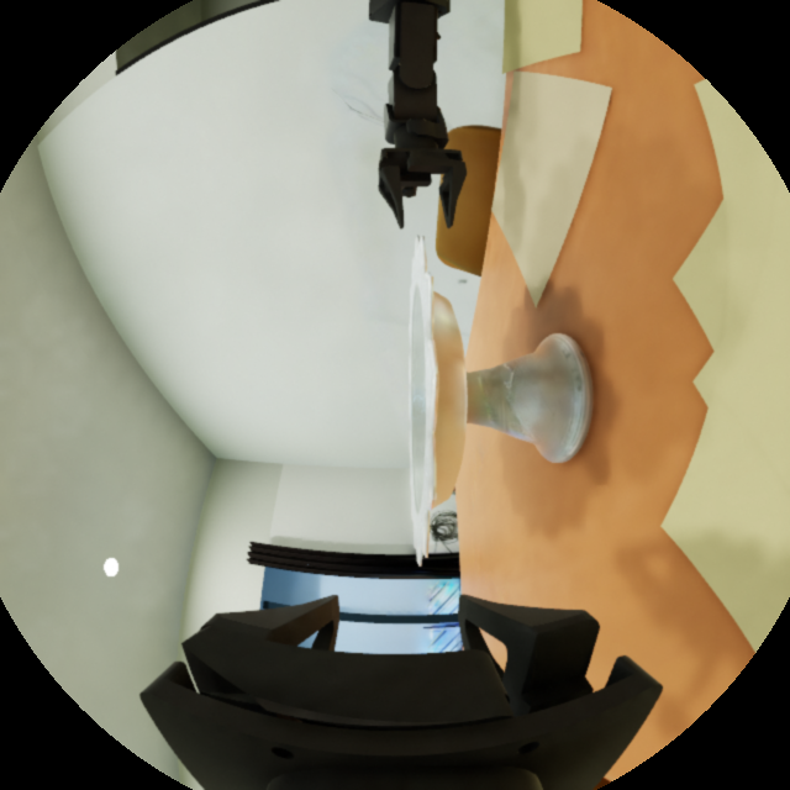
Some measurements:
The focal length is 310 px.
How far are the gripper fingertips from the napkin seen at x=556, y=168 (centimetres)? Leave out the unit.
Answer:
41.3
Distance, please: fingertips to the pedestal dish seen at x=532, y=412. Answer in centimetres. Leave out the unit.
Answer:
21.2
how much do we shift the wrist sideways to center the fingers on pixel x=621, y=196
Answer in centimetres.
Answer:
right 17.8
In the end effector's frame, what is the left/right and up/down move toward pixel x=623, y=415 (centimetres)?
Answer:
right 17.7 and up 9.3
What is the separation between the fingertips and pixel x=586, y=421 (centimetres)? Leave out the unit.
Answer:
22.2
Robot, how far forward along the approach axis is pixel x=621, y=196 from your fingertips (centimetres)? Leave out the unit.
Answer:
0.5
How much higher or lower than the tool line is pixel x=621, y=196, as seen by the wrist camera (centimetres)?
Answer:
up 26.0
